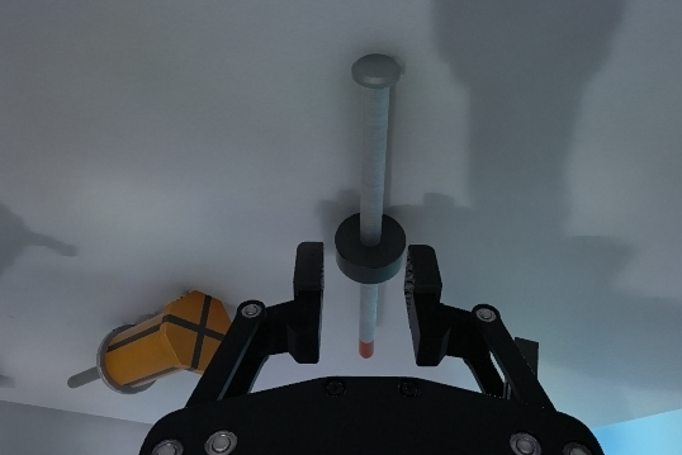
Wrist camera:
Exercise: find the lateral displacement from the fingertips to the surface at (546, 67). 54 mm right
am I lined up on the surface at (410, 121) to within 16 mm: no
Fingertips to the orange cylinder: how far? 137 mm
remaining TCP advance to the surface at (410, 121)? 35 mm
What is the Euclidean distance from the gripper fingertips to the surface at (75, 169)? 118 mm
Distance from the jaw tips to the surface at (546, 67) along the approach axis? 27 mm
